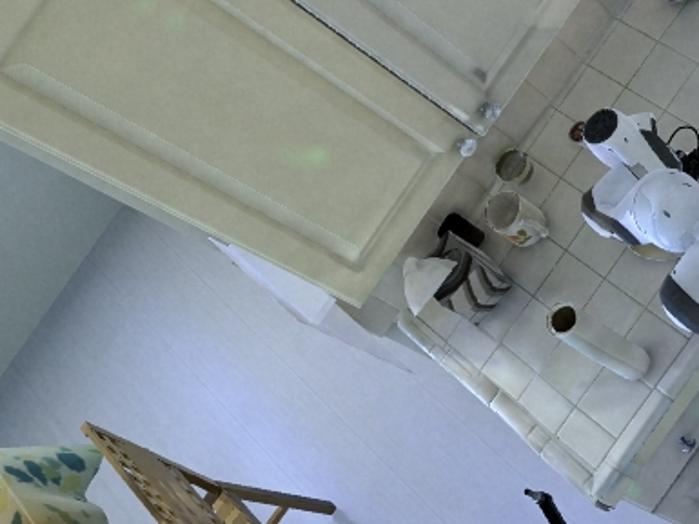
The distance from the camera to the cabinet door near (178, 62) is 2.0 metres.
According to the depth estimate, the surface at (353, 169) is 2.3 metres from the camera.
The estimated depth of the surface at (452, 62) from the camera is 2.3 metres.
